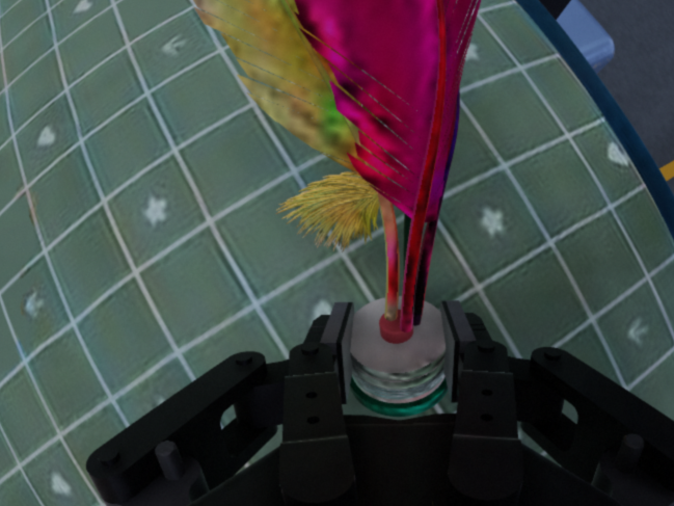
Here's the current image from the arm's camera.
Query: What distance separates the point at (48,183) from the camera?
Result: Its depth is about 21.9 cm.
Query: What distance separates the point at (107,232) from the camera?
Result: Its depth is about 21.3 cm.
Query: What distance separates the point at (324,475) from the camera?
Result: Its depth is about 5.9 cm.
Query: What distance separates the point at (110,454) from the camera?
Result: Its depth is about 7.2 cm.
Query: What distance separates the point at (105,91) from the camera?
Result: Its depth is about 22.6 cm.
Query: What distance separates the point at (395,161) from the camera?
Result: Its depth is about 9.9 cm.
